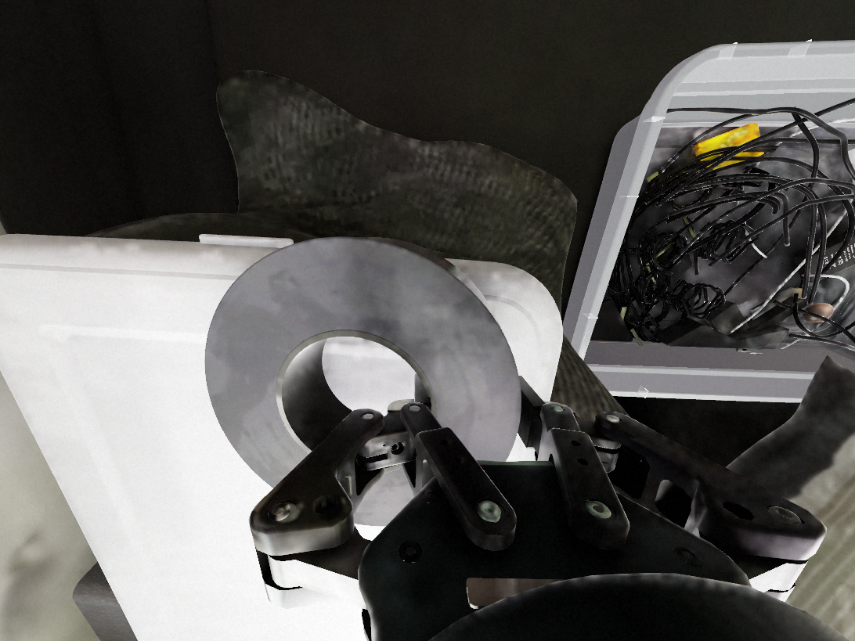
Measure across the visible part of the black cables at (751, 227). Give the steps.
Actual size ≈ 37.3 cm
Opposite edges: (751, 108), (751, 353)
Apparent size = 353 - 108 = 245 px
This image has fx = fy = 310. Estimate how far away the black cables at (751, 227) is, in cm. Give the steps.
Distance from the camera = focal length · actual size / apparent size = 310 · 37.3 / 245 = 47.2 cm
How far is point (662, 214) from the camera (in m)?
0.478
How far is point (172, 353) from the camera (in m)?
0.226
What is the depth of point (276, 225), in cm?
31.2
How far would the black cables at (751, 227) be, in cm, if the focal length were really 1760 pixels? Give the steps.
Distance from the camera = focal length · actual size / apparent size = 1760 · 37.3 / 245 = 268.0 cm
